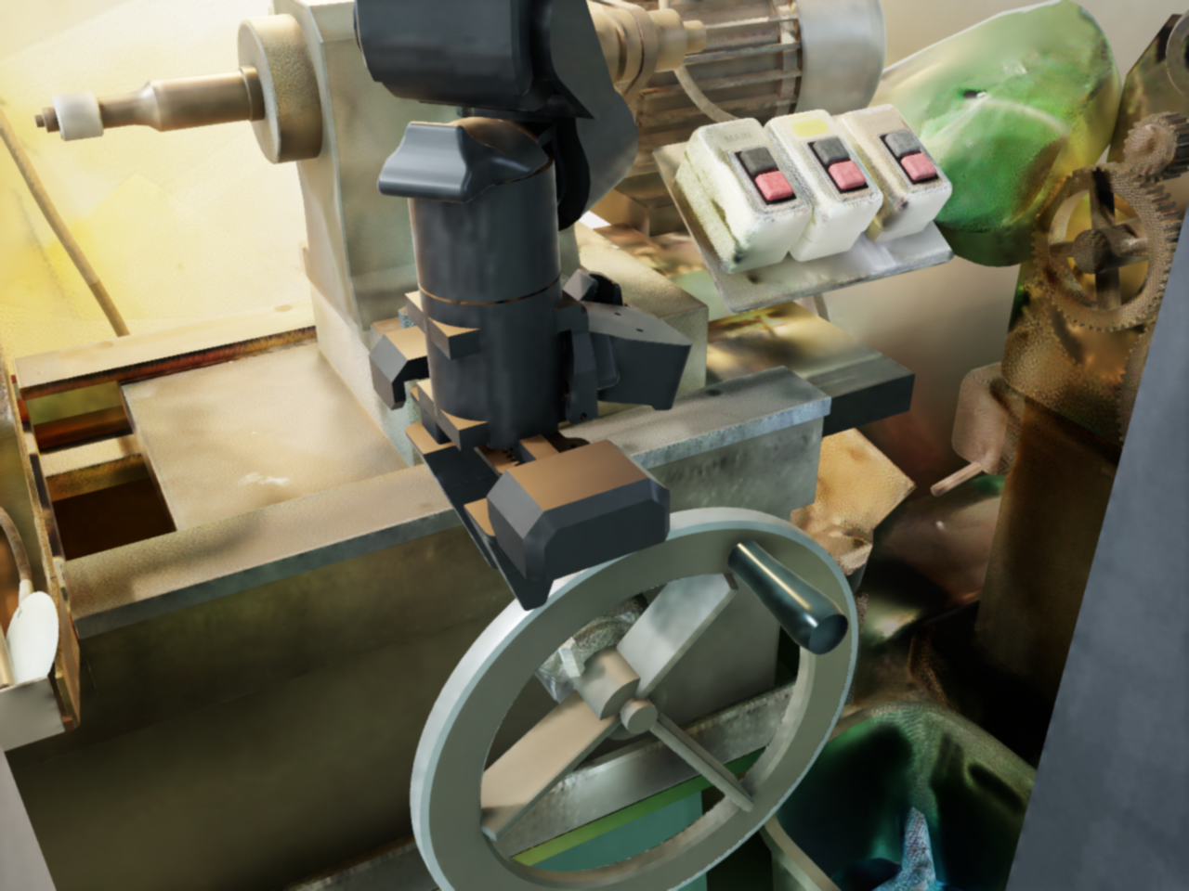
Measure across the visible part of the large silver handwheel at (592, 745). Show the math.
Physical size ~ 27.4 cm
Edge pixels: (417, 843), (854, 601)
Size in pixels = sqrt((854 - 417)**2 + (843 - 601)**2) = 500 px
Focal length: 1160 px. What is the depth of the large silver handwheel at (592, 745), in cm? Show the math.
Distance from the camera = focal length * physical size / size in pixels = 1160 * 27.4 / 500 = 63.6 cm
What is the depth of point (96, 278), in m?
0.89
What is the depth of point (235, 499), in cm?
64.3
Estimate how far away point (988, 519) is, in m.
1.92
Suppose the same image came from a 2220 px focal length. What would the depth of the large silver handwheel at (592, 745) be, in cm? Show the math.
Distance from the camera = focal length * physical size / size in pixels = 2220 * 27.4 / 500 = 121.7 cm
